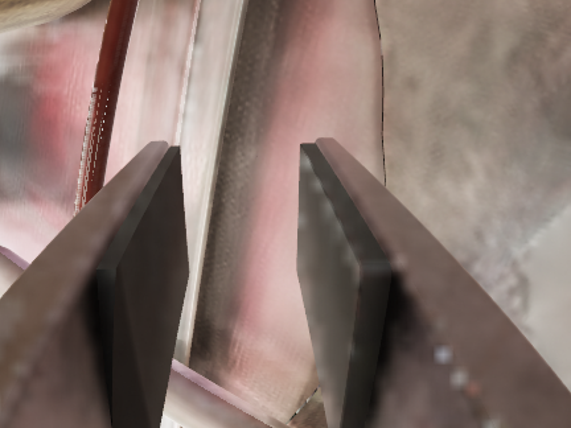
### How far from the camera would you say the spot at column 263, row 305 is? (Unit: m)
0.163 meters

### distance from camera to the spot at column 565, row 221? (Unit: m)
0.115 meters

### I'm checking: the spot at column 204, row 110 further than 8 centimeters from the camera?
yes

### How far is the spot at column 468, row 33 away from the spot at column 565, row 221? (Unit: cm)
5.7 centimeters

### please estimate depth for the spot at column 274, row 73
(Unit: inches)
5.3 inches

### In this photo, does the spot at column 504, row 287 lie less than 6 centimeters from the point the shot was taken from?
no

